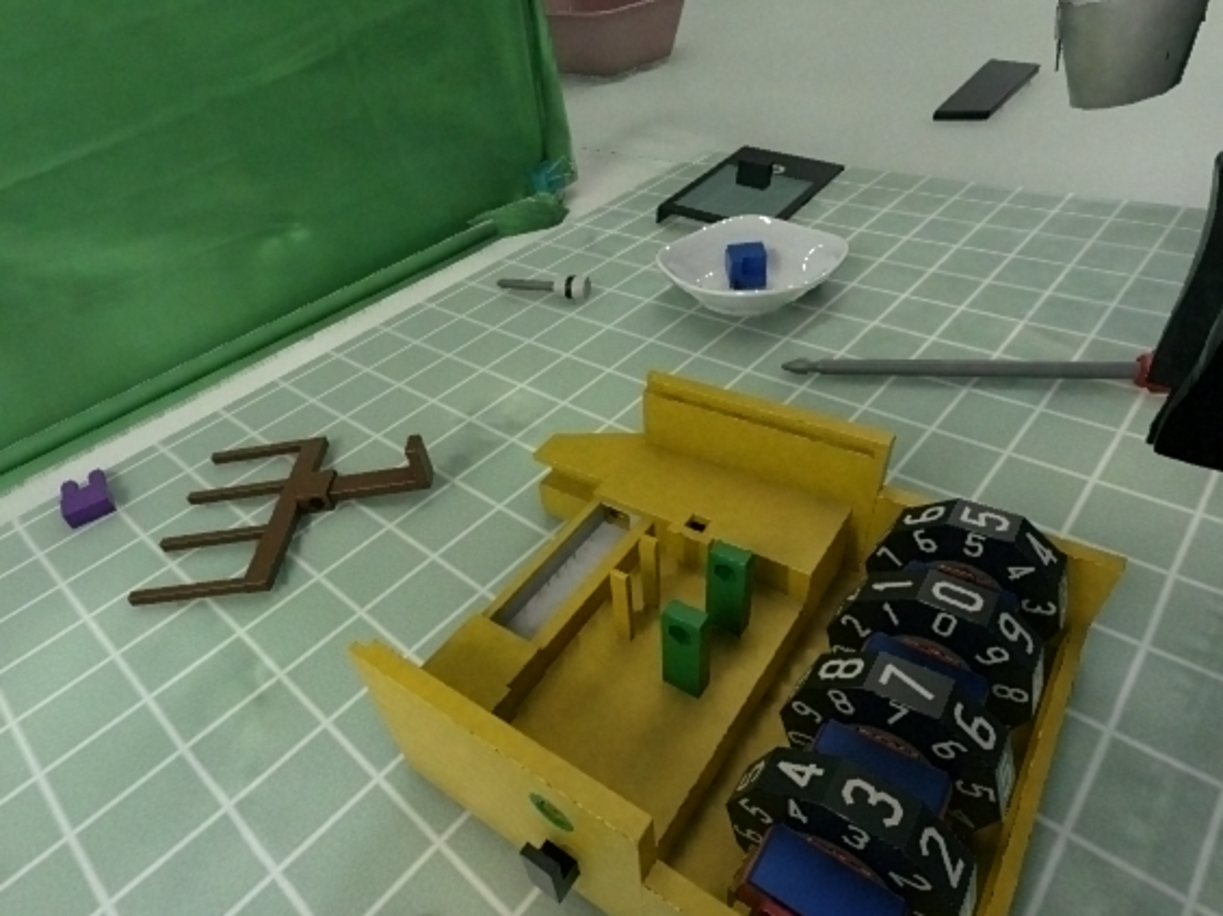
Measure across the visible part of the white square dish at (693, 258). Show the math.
Actual size ~ 12.6 cm
Opposite edges: (658, 265), (839, 265)
Size in the image = 839 - 658 = 181 px
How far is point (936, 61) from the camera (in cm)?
96.2
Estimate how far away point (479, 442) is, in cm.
44.0
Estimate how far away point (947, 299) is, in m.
0.495
